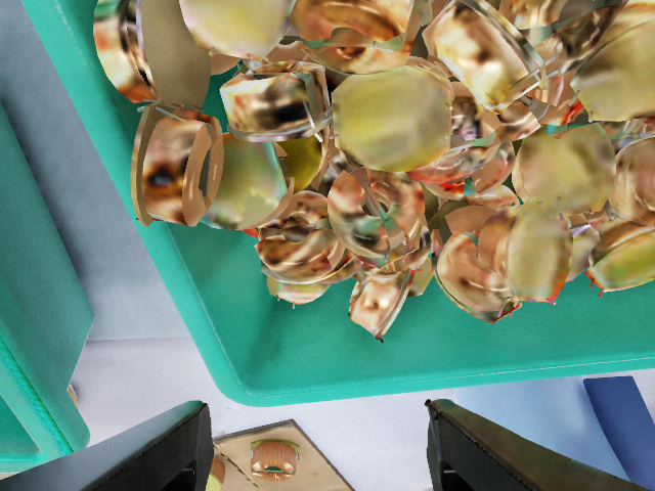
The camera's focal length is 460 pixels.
<question>Depth comparison between the copper coil near (266, 464) and the point at (258, 485): which is farther?</question>
<answer>The point at (258, 485) is further.</answer>
<question>how far the point at (89, 191) from the copper coil near (266, 464)
A rough figure will do.</question>
<answer>My estimate is 0.20 m.</answer>
<question>Give me the depth of the point at (291, 86). A rough figure will do.</question>
<answer>It's roughly 0.12 m from the lens.</answer>
<question>Depth of the point at (24, 226) from the viewer? A rough figure will do.</question>
<answer>Estimated at 0.18 m.</answer>
<question>What's the camera's distance to the point at (60, 165)? A rough figure will do.</question>
<answer>Roughly 0.19 m from the viewpoint.</answer>
<question>I want the one farther from the camera, the point at (429, 174) or the point at (89, 191).</question>
<answer>I think the point at (89, 191).</answer>
<question>Is the point at (307, 458) less than 0.2 m from the camera?</question>
<answer>No.</answer>
<question>Not the pixel distance, the real one: how far is the point at (24, 226) from the point at (258, 485)? A rough figure will do.</question>
<answer>About 0.25 m, straight-line.</answer>
